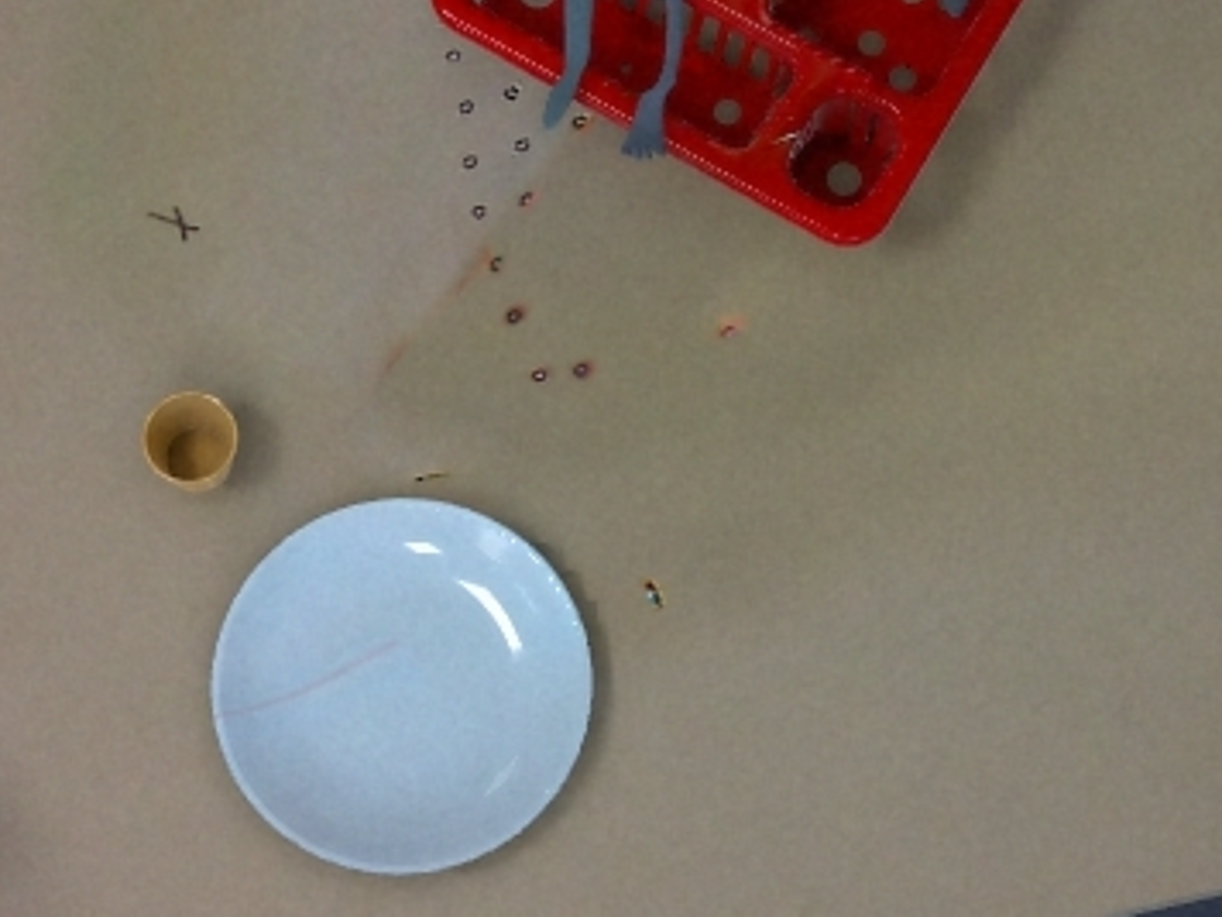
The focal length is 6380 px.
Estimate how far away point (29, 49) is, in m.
3.413
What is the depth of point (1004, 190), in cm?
339.3
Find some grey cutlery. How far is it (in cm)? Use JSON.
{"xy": [636, 142], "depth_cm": 332.4}
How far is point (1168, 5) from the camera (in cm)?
341.9
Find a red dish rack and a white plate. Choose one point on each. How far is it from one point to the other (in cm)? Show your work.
Red dish rack: pixel (777, 180), depth ~ 332.5 cm
White plate: pixel (423, 613), depth ~ 333.2 cm
Offset in the image plane ~ 29.2 cm
Depth offset = 333.2 - 332.5 = 0.7 cm
Distance = sqrt(offset in the image plane**2 + depth offset**2) = sqrt(29.2**2 + 0.7**2) = 29.2 cm
